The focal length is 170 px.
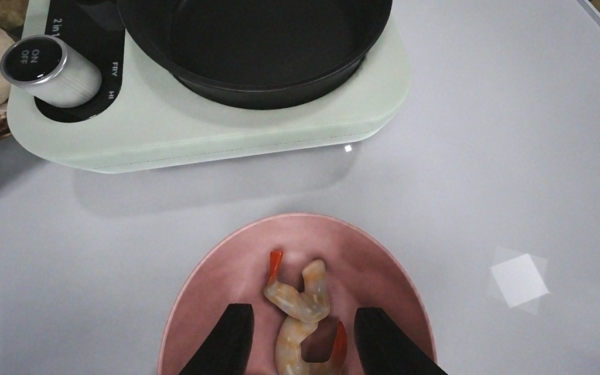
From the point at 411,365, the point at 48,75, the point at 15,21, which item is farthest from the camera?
the point at 15,21

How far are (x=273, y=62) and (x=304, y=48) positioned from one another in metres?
0.027

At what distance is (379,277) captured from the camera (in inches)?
4.35

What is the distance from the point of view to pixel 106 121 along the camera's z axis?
102 mm

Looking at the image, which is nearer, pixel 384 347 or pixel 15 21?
pixel 384 347

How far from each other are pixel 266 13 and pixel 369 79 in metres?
0.102

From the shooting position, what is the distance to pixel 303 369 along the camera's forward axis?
110 mm

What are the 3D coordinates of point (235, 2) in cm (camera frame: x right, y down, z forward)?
(-5.1, -14.8, 13.9)

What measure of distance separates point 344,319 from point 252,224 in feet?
0.334

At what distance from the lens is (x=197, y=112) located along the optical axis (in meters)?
0.105

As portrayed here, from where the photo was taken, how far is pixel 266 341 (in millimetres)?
123

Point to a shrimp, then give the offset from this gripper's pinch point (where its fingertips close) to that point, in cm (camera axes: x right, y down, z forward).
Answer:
(297, 305), offset (-0.3, 0.2, 1.5)

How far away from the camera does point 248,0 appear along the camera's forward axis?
140 millimetres

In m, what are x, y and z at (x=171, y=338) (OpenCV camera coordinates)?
(-0.062, 0.073, 0.084)

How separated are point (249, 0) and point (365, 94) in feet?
0.415

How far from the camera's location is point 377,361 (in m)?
0.068

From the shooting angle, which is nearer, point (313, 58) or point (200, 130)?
point (200, 130)

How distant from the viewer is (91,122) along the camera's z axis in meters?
0.102
